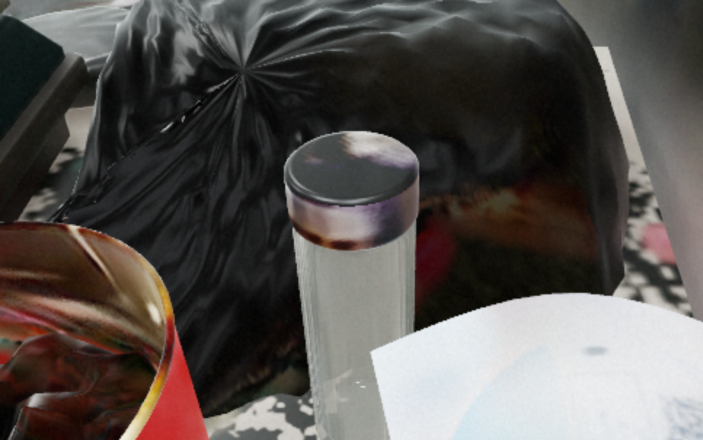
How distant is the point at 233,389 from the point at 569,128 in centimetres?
28.7

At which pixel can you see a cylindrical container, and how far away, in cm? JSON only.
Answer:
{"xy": [367, 296], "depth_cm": 32.0}

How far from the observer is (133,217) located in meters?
0.483

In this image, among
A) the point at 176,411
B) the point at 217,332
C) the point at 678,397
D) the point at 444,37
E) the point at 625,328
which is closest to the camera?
the point at 176,411

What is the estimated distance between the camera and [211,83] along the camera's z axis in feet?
1.695

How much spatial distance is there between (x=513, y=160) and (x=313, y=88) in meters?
0.154

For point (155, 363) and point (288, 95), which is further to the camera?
point (288, 95)

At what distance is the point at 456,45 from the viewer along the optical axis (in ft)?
1.669

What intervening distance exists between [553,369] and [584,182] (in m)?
0.199

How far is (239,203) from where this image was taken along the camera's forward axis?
18.62 inches

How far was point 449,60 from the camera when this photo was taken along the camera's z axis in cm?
49.7

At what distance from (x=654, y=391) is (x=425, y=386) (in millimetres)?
102

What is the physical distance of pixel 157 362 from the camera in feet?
1.022

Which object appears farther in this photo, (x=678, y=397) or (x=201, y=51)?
(x=201, y=51)

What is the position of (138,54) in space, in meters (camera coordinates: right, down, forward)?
(-0.166, -0.130, 0.541)

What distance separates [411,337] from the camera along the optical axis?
33.9 centimetres

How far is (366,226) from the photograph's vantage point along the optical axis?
0.965 ft

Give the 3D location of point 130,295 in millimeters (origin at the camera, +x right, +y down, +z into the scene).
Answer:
(-92, 31, 289)
